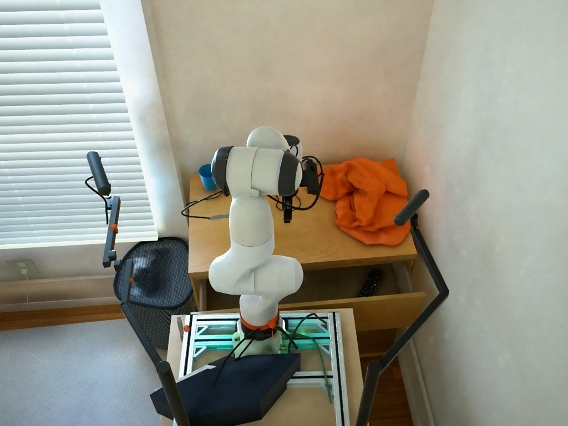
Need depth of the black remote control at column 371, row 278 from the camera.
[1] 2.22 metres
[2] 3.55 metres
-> [1]
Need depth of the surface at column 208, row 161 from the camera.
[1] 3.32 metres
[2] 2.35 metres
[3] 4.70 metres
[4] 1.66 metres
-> [2]
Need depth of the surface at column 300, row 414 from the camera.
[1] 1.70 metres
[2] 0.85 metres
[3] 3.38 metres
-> [1]
